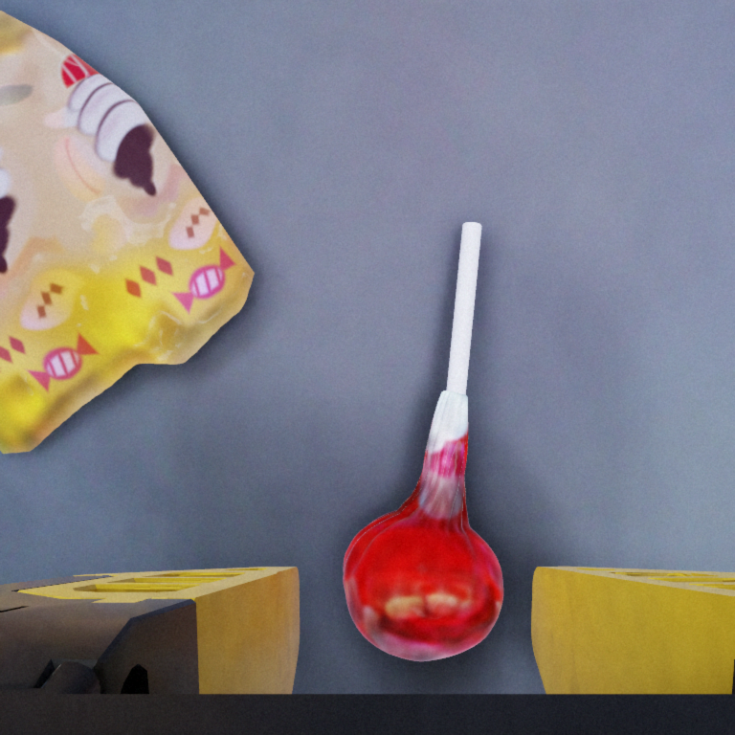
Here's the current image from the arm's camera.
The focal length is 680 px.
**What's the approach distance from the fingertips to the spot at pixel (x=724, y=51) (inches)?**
0.8 in.

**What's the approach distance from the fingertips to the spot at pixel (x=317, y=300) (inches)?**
0.8 in.

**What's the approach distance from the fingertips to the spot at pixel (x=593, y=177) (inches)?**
0.8 in.

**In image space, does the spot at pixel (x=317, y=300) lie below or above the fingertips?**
Above.

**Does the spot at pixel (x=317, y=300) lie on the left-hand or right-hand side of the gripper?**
Left.

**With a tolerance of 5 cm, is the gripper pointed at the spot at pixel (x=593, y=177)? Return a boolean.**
False

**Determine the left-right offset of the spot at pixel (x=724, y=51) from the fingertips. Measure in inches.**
Right: 2.2 in.

